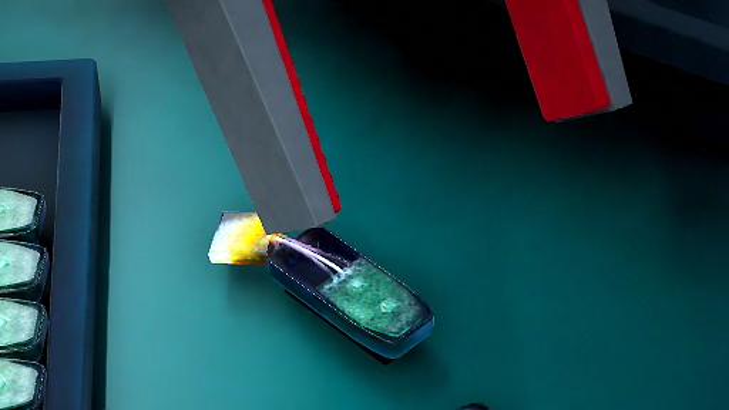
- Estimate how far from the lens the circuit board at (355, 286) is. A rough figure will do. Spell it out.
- fifty-five centimetres
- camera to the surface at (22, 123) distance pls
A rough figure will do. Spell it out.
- sixty-two centimetres
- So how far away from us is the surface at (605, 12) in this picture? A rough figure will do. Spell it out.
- forty-five centimetres
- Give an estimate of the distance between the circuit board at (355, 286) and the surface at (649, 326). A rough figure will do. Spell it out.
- eight centimetres
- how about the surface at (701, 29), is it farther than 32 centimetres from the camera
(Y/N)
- Y
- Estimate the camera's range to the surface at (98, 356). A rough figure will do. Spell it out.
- fifty-six centimetres
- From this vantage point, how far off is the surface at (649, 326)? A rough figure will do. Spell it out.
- fifty-six centimetres
